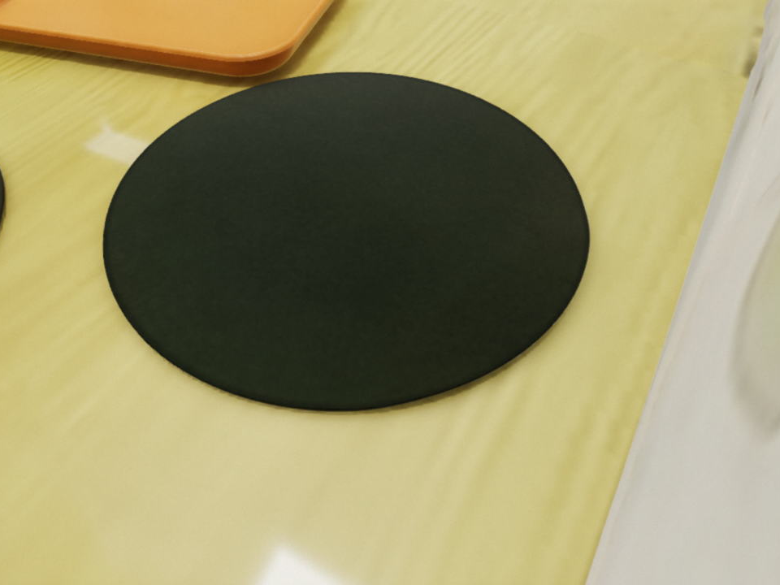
1. What is the depth value of the black trivet at (387, 243)? Reply in plain English.
The black trivet at (387, 243) has a depth from the camera of 0.182 metres.
2. Does a 0.1 metres opening suffice to grasp the black trivet at (387, 243) across its width?
No.
